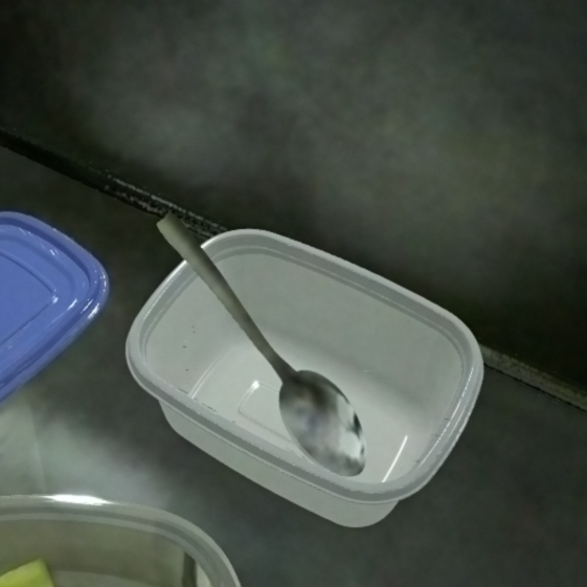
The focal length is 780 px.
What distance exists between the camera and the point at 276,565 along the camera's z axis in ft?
1.18

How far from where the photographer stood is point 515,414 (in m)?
0.42

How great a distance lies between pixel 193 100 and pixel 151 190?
89 mm

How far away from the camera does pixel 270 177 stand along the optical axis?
437 millimetres

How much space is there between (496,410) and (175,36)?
257 mm

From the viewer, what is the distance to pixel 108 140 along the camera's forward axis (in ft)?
1.61

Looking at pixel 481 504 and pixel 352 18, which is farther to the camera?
pixel 481 504

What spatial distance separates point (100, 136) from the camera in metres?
0.49

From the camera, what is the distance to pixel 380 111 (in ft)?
1.22

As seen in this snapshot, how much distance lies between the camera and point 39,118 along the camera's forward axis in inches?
20.18

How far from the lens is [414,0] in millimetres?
328

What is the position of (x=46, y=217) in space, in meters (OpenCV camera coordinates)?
(-0.158, -0.049, 0.497)

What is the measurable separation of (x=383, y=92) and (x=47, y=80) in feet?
0.75

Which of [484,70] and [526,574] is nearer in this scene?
[484,70]

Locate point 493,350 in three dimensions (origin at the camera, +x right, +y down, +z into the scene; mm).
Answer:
(110, 31, 434)

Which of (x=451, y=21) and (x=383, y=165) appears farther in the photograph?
(x=383, y=165)

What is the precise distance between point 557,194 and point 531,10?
0.269 ft
